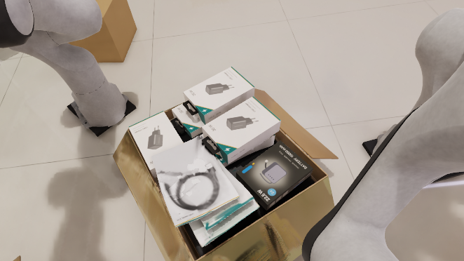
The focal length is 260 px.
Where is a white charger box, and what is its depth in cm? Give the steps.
Pixel: (259, 126)
Edges: (208, 149), (269, 110)
Size in pixels = √((269 − 208)² + (149 − 110)²) = 72 px
Actual size ≈ 16.7 cm
Depth = focal length × actual size / size in pixels = 260 × 16.7 / 72 = 60.3 cm
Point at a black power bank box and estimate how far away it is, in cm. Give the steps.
Pixel: (277, 181)
Edges: (259, 155), (289, 192)
Size in pixels = √((289 − 259)² + (192 − 155)²) = 48 px
Actual size ≈ 10.2 cm
Depth = focal length × actual size / size in pixels = 260 × 10.2 / 48 = 55.2 cm
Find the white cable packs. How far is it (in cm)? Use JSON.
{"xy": [207, 208], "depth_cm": 47.6}
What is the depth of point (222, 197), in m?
0.485
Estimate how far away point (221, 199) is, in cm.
48.3
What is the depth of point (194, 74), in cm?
102.2
